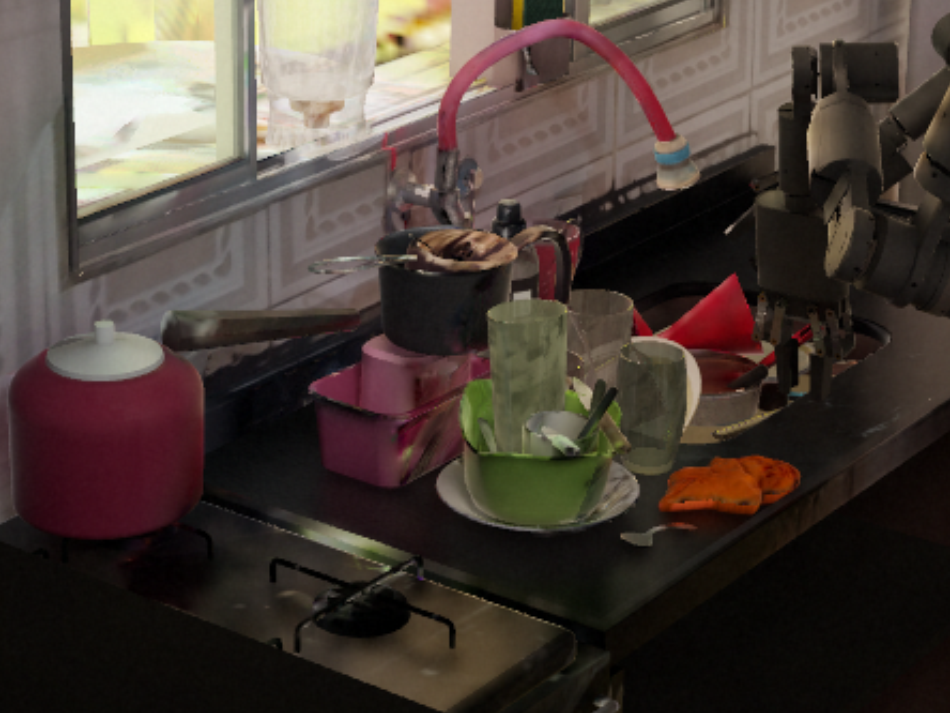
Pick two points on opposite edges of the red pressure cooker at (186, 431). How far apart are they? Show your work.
Actual size ≈ 18.4 cm
Edge pixels: (181, 310), (190, 509)
Apparent size = sqrt((190 - 181)^2 + (509 - 310)^2) = 199 px
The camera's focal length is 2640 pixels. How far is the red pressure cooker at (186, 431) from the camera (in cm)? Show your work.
Distance from the camera = focal length * actual size / apparent size = 2640 * 18.4 / 199 = 244.1 cm
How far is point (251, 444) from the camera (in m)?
2.74
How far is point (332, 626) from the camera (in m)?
2.29
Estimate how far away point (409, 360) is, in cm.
264.0
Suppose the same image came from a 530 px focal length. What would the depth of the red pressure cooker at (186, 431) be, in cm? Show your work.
Distance from the camera = focal length * actual size / apparent size = 530 * 18.4 / 199 = 49.0 cm
